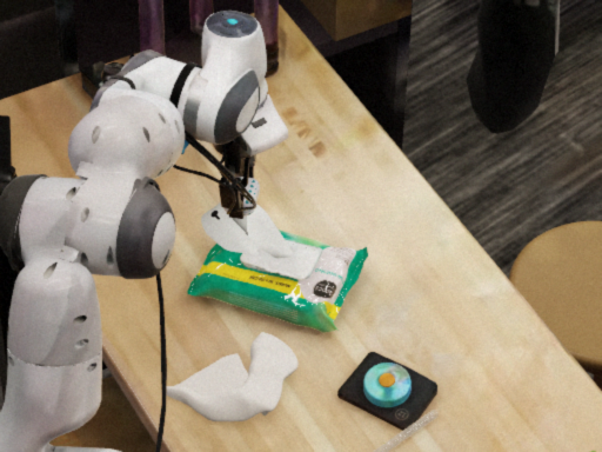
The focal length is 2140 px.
Check whether the distance from the camera to the thin black rectangular slab near (x=419, y=394) exceeds 5.4 ft.
Answer:
Yep
What distance separates the clear plastic tube near (x=385, y=449) from the camera? A rough figure will do.
Answer:
Close to 10 ft.
If I'm looking through this camera, how far away is the crumpled white wipe near (x=258, y=387)? A rough figure will do.
Answer:
Depth: 10 ft.
Checking: how far is the spot at pixel (x=513, y=407) from my camera right now? A rough figure will do.
Answer:
I'd say 10 ft.
How far into the scene is the spot at pixel (x=466, y=305), counting from the camera? A rough figure will do.
Answer:
It's roughly 11 ft from the lens.
distance from camera to the spot at pixel (x=469, y=251)? A rough figure will do.
Answer:
I'd say 11 ft.
